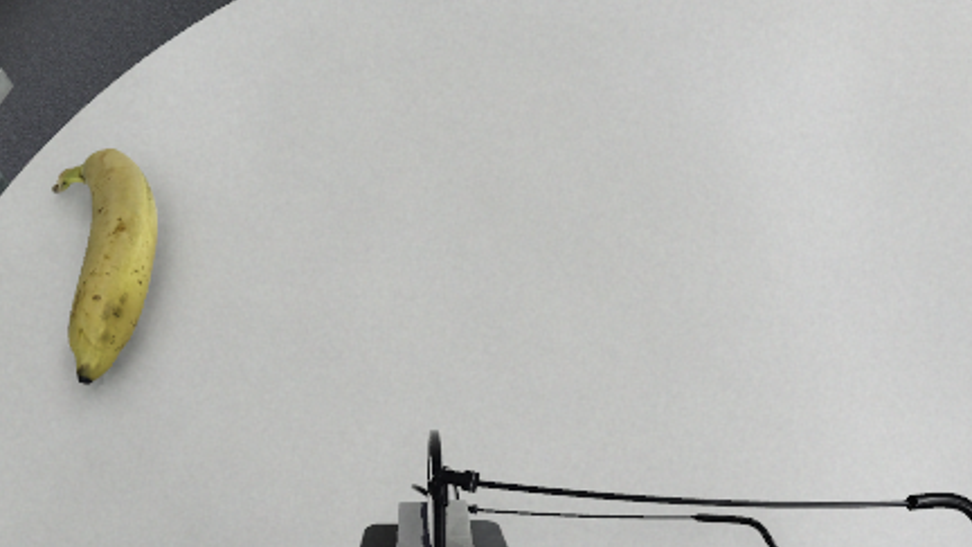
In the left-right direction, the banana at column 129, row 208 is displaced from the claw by 0.170 m left.
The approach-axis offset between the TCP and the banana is 0.203 m.
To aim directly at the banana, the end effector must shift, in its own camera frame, up.
